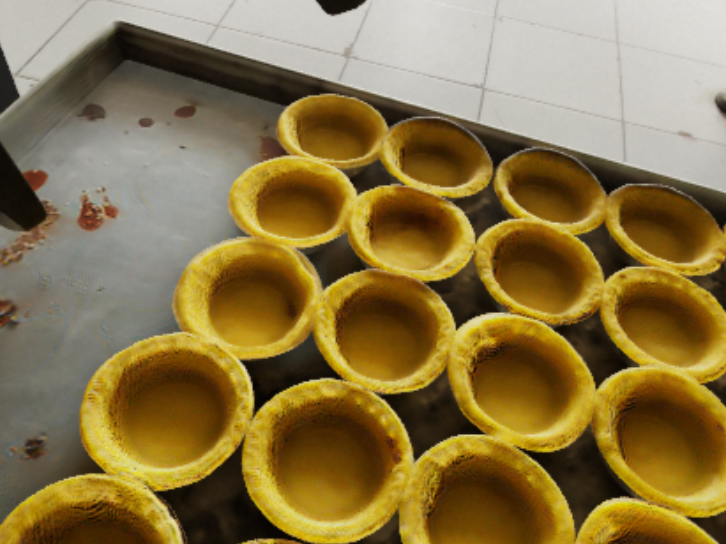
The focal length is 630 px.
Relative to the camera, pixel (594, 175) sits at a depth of 15 in.
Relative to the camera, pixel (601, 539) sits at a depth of 10 in.
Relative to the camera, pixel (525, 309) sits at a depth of 12 in.
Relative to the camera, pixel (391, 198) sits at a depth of 13 in.
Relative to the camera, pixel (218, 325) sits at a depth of 11 in.
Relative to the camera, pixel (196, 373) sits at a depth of 10 in.
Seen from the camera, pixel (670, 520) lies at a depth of 10 in.
